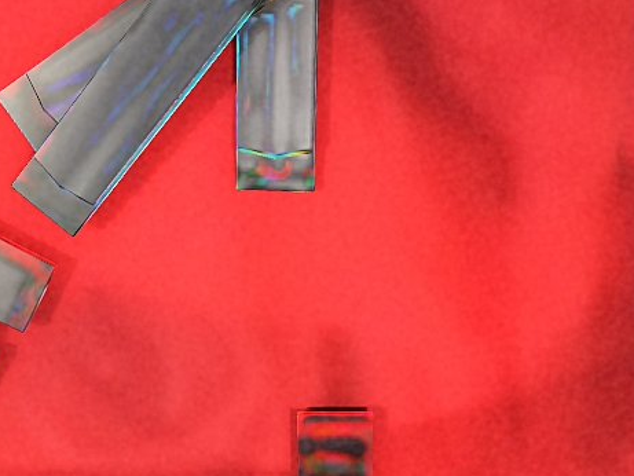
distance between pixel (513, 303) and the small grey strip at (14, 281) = 2.5in
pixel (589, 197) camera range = 4.6in
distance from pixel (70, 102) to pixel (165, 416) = 1.7in
